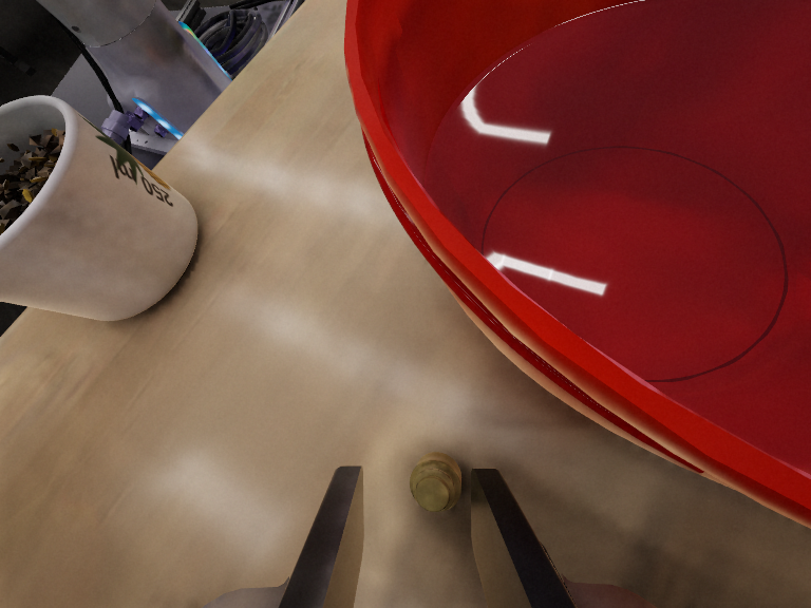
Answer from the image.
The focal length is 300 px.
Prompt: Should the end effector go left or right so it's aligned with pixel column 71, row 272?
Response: left

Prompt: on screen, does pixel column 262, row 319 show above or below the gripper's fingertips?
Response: above

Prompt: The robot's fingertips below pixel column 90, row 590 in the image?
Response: no

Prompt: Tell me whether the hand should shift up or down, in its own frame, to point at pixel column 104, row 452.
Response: down

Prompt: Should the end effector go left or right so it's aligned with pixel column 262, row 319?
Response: left

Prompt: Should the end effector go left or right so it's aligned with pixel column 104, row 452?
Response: left

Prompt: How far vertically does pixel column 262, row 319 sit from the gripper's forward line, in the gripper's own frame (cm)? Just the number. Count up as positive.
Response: 4.1

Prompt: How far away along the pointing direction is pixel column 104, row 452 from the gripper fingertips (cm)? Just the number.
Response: 5.3

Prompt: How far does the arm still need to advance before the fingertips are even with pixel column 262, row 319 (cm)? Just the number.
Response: 5.8

